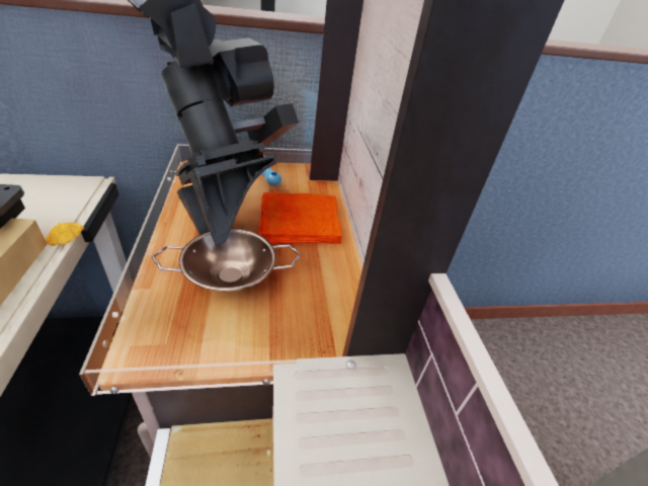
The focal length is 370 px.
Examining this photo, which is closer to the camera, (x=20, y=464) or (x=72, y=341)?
(x=20, y=464)

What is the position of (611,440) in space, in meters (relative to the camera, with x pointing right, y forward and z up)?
(0.637, 0.813, -0.440)

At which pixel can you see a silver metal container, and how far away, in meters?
(208, 263), 0.420 meters

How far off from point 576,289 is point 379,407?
995 millimetres

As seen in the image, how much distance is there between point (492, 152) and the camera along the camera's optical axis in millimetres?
210

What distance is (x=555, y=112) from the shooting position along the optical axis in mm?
675

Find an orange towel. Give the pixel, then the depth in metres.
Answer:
[287,214], 0.508 metres

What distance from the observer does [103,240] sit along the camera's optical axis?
63.3 centimetres

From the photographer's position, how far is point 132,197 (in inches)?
26.84

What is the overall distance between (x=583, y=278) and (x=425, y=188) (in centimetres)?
102.7

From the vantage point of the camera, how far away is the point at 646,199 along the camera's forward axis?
0.843 metres

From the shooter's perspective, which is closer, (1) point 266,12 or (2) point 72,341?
(1) point 266,12

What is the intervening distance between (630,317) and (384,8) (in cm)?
124.2

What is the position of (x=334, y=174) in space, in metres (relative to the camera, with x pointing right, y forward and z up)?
(0.018, 0.605, 0.113)

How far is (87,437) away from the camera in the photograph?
0.621m

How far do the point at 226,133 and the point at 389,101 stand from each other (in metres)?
0.189

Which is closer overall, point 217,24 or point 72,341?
point 217,24

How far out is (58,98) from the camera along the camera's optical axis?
56.0cm

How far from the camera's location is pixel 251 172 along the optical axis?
438 mm
